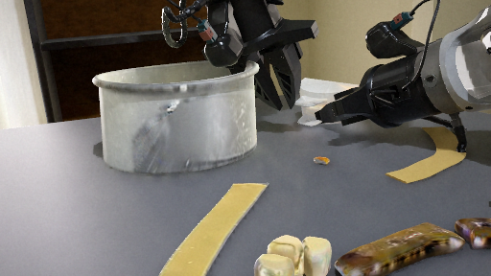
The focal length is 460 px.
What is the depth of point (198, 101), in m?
0.438
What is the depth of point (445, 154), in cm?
45.4
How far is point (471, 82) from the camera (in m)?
0.436
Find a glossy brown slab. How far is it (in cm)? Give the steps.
Pixel: (386, 263)
Edge pixels: (393, 233), (404, 267)
Size in pixels = √((404 − 393)² + (267 − 233)²) = 36 px
Actual size ≈ 2.2 cm
Distance = focal length × actual size / size in pixels = 460 × 2.2 / 36 = 28.1 cm
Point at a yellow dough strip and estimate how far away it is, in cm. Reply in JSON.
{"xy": [219, 229], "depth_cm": 32.1}
